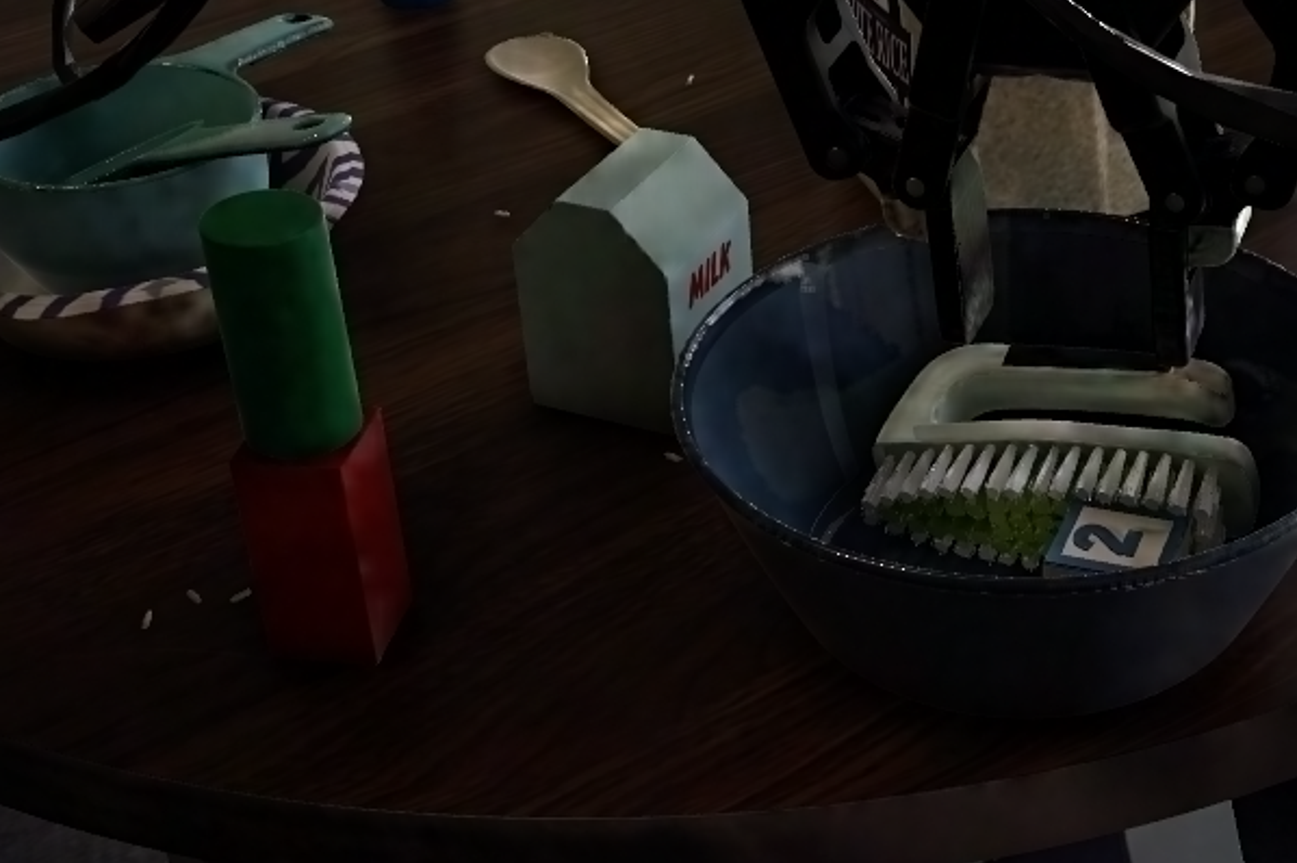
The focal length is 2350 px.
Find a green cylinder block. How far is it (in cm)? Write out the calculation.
Location: (278, 380)
Edges: (254, 191), (313, 457)
Span in pixels = √((313 − 254)² + (457 − 191)²) = 272 px
Actual span ≈ 6.5 cm
Depth = focal length × actual span ÷ span in pixels = 2350 × 6.5 ÷ 272 = 56.2 cm
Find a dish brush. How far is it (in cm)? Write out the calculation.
Location: (1007, 467)
Edges: (874, 458), (1253, 458)
Span in pixels = 1253 − 874 = 379 px
Actual span ≈ 10.4 cm
Depth = focal length × actual span ÷ span in pixels = 2350 × 10.4 ÷ 379 = 64.5 cm
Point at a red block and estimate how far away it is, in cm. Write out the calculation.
Location: (291, 525)
Edges: (249, 559), (401, 529)
Span in pixels = √((401 − 249)² + (559 − 529)²) = 155 px
Actual span ≈ 3.9 cm
Depth = focal length × actual span ÷ span in pixels = 2350 × 3.9 ÷ 155 = 59.1 cm
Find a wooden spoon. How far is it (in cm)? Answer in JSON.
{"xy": [545, 72], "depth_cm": 89.6}
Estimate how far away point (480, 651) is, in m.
0.604
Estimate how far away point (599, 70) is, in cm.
90.2
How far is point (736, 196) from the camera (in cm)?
69.1
